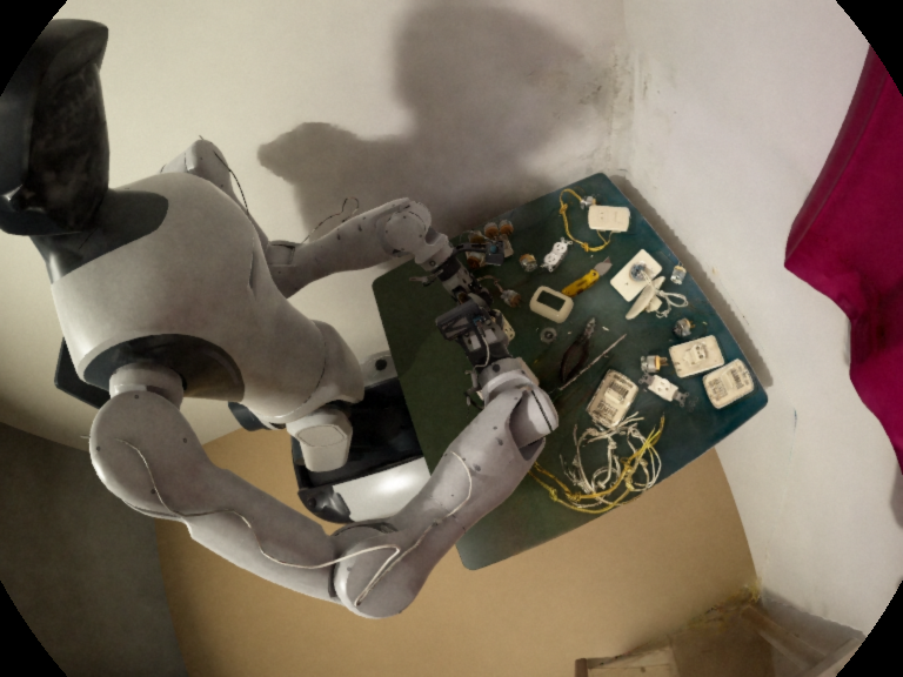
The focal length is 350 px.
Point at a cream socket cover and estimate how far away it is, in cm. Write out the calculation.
Position in the image: (539, 309)
Edge pixels: (533, 295), (568, 313)
Size in pixels = sqrt((568 - 533)**2 + (313 - 295)**2) = 39 px
Real size ~ 9.0 cm
Distance from the camera = focal length * real size / size in pixels = 350 * 9.0 / 39 = 80.8 cm
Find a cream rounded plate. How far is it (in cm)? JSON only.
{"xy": [729, 384], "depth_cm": 55.9}
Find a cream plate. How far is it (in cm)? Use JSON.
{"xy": [621, 279], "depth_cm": 74.1}
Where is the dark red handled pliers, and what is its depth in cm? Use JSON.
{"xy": [574, 371], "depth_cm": 70.0}
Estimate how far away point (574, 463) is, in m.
0.62
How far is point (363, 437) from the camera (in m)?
1.17
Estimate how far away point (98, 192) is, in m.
0.21
